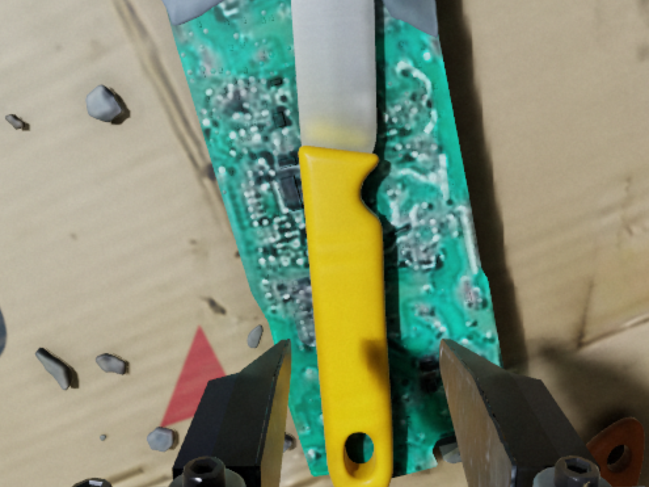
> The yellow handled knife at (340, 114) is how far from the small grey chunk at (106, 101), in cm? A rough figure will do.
Around 8 centimeters
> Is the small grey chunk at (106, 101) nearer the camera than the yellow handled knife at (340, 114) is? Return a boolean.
False
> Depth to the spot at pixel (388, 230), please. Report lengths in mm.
Around 186 millimeters
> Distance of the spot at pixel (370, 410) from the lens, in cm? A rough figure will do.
Around 19 centimeters
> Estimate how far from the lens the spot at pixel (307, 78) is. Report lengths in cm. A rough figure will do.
Around 17 centimeters
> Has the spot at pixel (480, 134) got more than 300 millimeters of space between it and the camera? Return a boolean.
False
